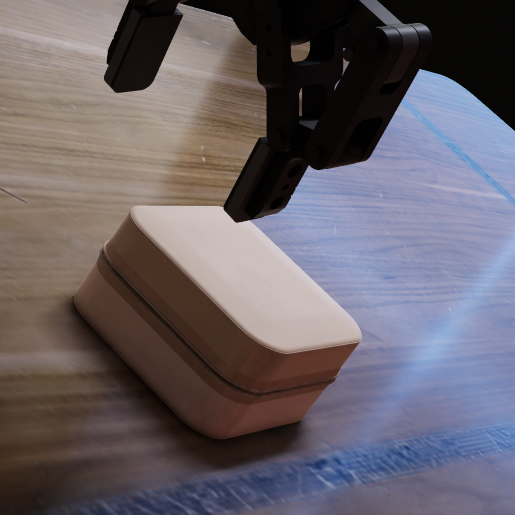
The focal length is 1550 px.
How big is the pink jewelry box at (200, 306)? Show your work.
Physical span ≈ 12.2 cm
Opposite edges: (118, 228), (309, 409)
Span in pixels = √((309 − 118)² + (409 − 228)²) = 263 px
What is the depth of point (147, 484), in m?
0.59
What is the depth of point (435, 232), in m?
1.09
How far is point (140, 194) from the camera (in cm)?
82.8
